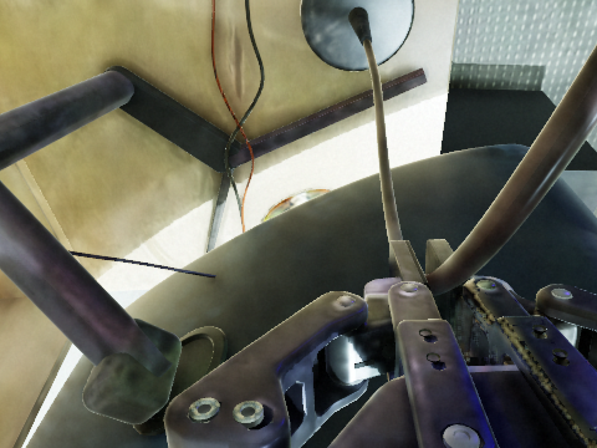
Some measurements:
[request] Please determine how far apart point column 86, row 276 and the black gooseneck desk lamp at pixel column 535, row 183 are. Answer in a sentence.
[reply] distance from point column 86, row 276 to the black gooseneck desk lamp at pixel column 535, row 183 is roughly 14.2 inches
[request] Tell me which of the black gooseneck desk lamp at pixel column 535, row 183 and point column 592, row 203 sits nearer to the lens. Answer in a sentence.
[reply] Of point column 592, row 203 and the black gooseneck desk lamp at pixel column 535, row 183, the one nearer the lens is the black gooseneck desk lamp at pixel column 535, row 183.
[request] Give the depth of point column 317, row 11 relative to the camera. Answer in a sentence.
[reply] From where the picture was taken, point column 317, row 11 is about 18.4 inches away.
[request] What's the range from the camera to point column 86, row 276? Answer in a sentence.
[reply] The range from the camera to point column 86, row 276 is 14.6 inches.
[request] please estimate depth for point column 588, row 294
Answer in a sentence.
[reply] Point column 588, row 294 has a depth from the camera of 4.6 inches.
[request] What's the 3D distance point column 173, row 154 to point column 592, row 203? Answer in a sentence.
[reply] The estimated distance from point column 592, row 203 to point column 173, row 154 is 38.2 inches.
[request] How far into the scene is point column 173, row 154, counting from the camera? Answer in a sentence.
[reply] The camera depth at point column 173, row 154 is 25.8 inches.
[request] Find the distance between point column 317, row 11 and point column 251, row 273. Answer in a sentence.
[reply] From point column 317, row 11 to point column 251, row 273 it is 10.8 inches.
